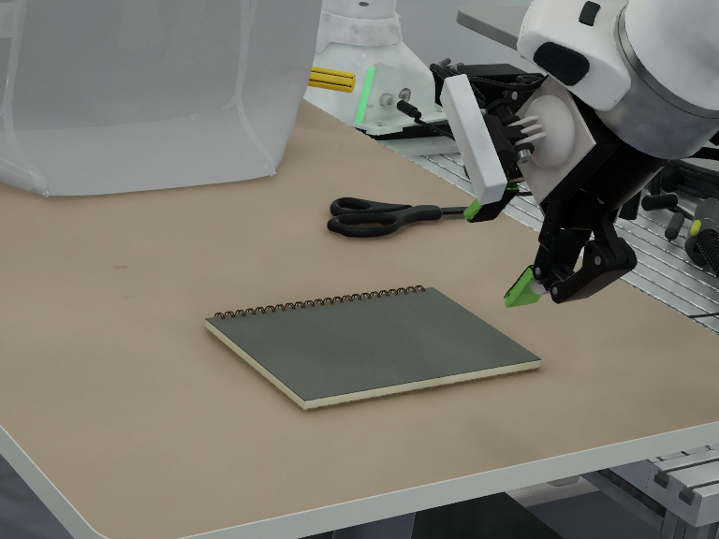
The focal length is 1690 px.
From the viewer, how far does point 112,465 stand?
3.393ft

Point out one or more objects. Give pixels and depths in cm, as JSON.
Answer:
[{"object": "scissors", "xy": [384, 211], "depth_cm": 150.4}, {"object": "spiral notebook", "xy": [334, 336], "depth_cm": 123.6}]

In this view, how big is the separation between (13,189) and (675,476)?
615 millimetres

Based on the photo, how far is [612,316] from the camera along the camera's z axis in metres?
1.37

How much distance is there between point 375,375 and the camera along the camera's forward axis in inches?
46.60

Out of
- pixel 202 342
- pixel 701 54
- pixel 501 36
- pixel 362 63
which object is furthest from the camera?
pixel 501 36

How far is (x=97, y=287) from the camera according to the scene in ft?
4.21

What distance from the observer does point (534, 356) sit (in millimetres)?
1252

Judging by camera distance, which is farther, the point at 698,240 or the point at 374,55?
the point at 374,55

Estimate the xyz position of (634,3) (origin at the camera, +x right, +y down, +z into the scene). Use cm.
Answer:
(15.5, -15.0, 95.4)

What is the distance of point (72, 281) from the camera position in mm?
1289

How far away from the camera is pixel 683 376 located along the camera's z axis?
1.28 m

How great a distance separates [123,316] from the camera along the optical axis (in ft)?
4.07

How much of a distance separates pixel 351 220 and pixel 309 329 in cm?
25.7

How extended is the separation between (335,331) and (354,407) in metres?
0.10

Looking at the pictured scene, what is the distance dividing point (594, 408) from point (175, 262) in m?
0.36

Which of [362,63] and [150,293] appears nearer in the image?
[150,293]

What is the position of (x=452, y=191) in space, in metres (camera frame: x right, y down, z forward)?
(0.089, -0.074, 1.612)
